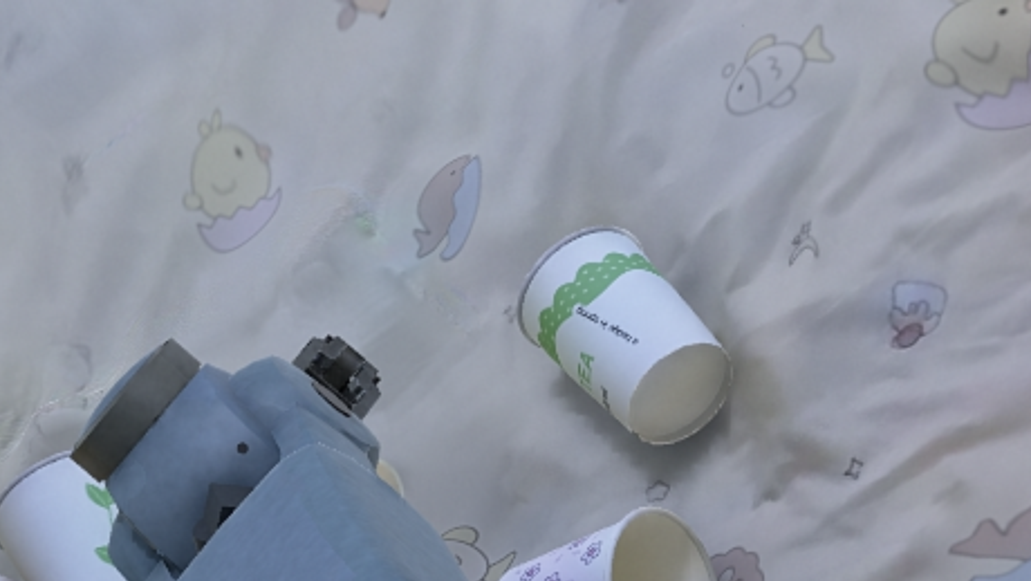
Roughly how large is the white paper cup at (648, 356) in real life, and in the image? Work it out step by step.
Real size ≈ 10.0 cm
Edges: (544, 252), (711, 419)
Size in the image = √((711 − 544)² + (419 − 252)²) = 236 px
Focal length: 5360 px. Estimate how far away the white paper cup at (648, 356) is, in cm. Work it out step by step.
Depth = focal length × real size ÷ size in the image = 5360 × 10.0 ÷ 236 = 227.1 cm
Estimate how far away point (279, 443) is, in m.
1.906
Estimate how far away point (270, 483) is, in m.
1.848
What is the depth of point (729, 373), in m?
2.259
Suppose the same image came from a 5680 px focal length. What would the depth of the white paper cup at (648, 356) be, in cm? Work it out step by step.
Depth = focal length × real size ÷ size in the image = 5680 × 10.0 ÷ 236 = 240.7 cm
